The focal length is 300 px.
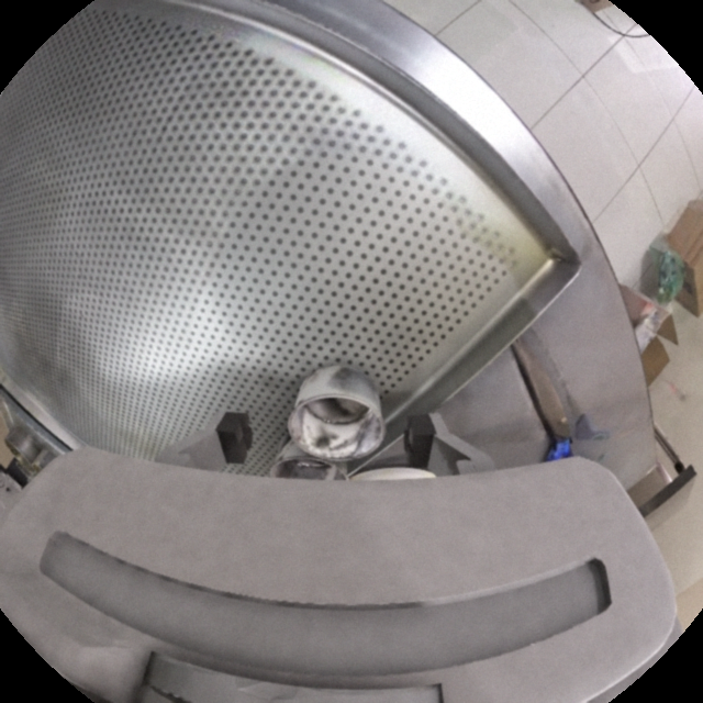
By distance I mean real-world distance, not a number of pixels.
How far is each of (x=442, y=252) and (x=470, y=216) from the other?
18 mm

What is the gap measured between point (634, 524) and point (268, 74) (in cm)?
18.4

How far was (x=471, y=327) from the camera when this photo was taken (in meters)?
0.125

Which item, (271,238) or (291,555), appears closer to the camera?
(291,555)

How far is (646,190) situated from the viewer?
72.1 cm

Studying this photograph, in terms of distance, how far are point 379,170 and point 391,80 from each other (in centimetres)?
3.4

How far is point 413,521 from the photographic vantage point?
6.4cm

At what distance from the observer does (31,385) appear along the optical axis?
162mm

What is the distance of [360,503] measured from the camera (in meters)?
0.069

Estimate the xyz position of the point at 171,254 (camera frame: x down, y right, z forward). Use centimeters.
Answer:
(-4.2, -7.7, 10.9)

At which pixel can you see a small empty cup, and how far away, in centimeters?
[342, 416], 15.4 centimeters

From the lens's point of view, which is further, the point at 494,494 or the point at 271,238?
the point at 271,238

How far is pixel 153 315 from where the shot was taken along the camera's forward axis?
12.5 cm

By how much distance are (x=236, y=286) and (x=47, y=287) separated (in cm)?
13.9

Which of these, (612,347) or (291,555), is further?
(612,347)

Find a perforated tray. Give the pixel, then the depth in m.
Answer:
(55, 445), 0.197 m

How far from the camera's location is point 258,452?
0.576 feet

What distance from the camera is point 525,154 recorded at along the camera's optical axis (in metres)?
0.085

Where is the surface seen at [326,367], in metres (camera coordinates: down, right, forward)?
(0.007, -0.011, 0.135)
